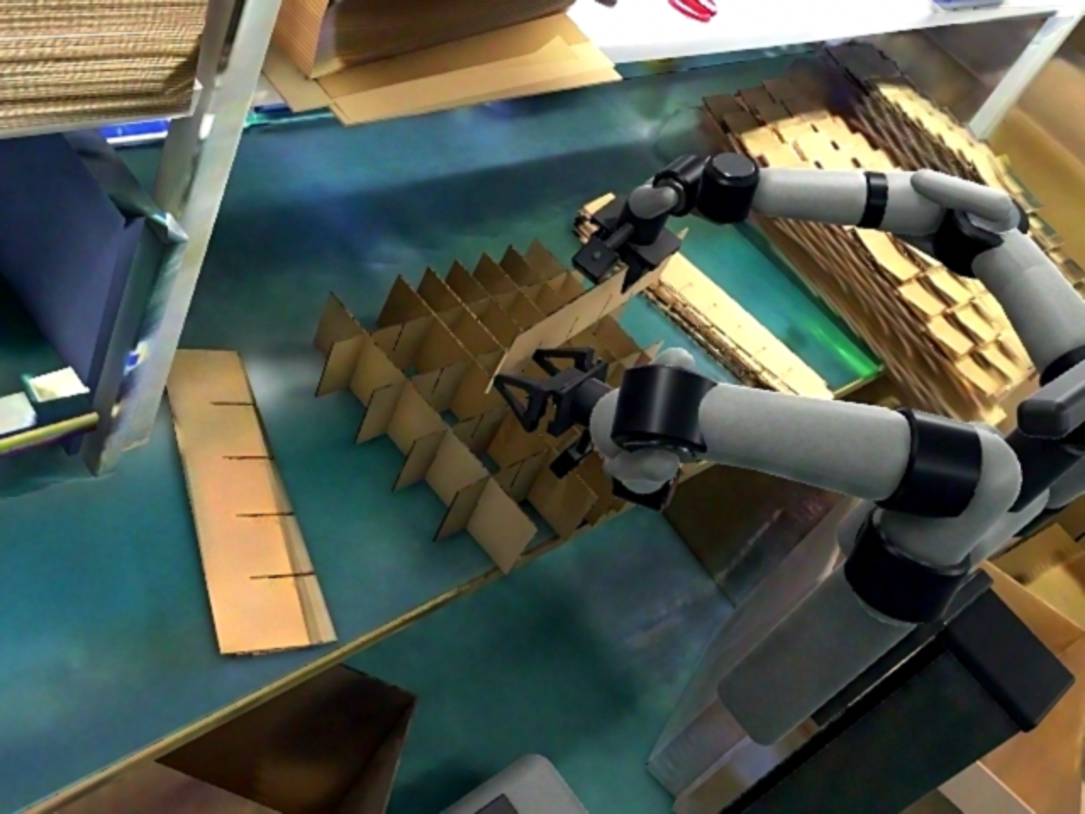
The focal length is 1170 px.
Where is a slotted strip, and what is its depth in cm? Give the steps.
Position in the image: (234, 560)
Endpoints: (191, 510), (270, 490)
Size in pixels = √((270 − 191)² + (510 − 490)²) = 81 px
Physical size ≈ 9.9 cm
Depth = focal length × physical size ÷ size in pixels = 1170 × 9.9 ÷ 81 = 143.0 cm
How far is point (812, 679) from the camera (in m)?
1.238
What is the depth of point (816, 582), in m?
2.111
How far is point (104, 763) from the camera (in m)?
1.117
